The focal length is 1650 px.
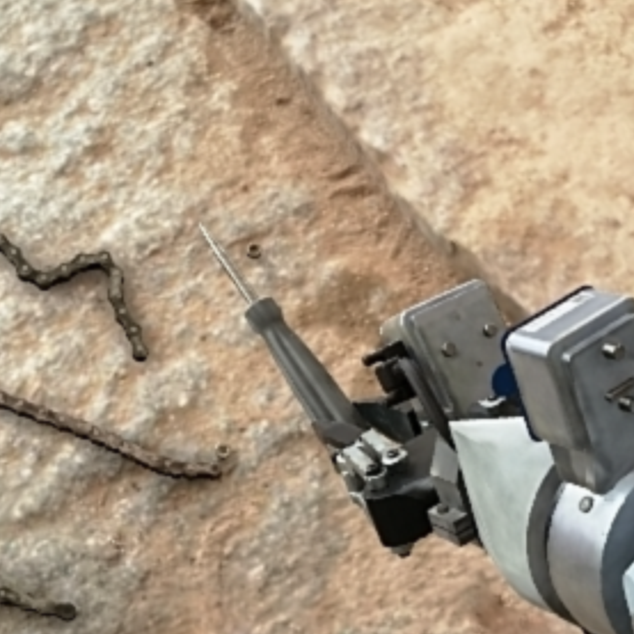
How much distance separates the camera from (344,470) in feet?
2.336

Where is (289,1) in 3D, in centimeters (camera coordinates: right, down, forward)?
(-1.7, -18.9, 99.3)

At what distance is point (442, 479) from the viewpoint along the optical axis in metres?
0.645

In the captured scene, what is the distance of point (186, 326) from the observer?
918 millimetres

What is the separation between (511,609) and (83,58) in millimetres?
410

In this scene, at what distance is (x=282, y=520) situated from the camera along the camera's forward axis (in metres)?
0.879

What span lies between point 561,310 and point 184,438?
1.209 feet

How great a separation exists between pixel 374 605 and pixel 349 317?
16.5cm

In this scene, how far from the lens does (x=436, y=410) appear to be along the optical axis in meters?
0.619

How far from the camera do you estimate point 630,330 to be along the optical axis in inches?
21.77

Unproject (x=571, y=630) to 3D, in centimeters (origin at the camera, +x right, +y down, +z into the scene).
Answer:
(13.3, 16.5, 86.9)

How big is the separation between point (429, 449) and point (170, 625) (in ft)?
0.753

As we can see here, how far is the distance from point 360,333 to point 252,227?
0.088 meters

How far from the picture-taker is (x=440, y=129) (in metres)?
0.951

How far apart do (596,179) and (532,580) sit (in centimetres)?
39.2

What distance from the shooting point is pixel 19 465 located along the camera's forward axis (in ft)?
2.888

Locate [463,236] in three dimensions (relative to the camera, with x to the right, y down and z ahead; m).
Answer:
(0.081, -0.044, 0.924)

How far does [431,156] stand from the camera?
37.19 inches
